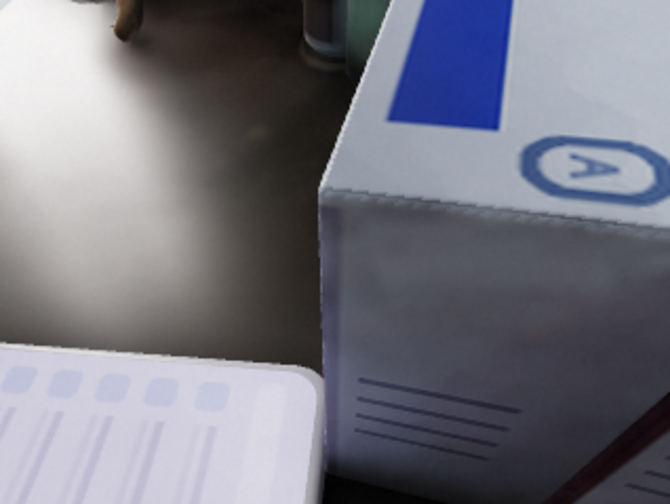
Operator: Kindly provide the distance between the point at (x=494, y=15) and the point at (x=249, y=102). Answer in centimetres. Format: JSON
Robot: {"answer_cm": 16.4}
Operator: Between the point at (x=314, y=275) and the point at (x=87, y=393), what's the distance? Answer in centimetres. Format: JSON
Robot: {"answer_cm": 7.5}
Operator: Which of these two is further from the camera: the point at (x=249, y=102), the point at (x=87, y=393)? Format: JSON
Robot: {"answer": "point at (x=249, y=102)"}
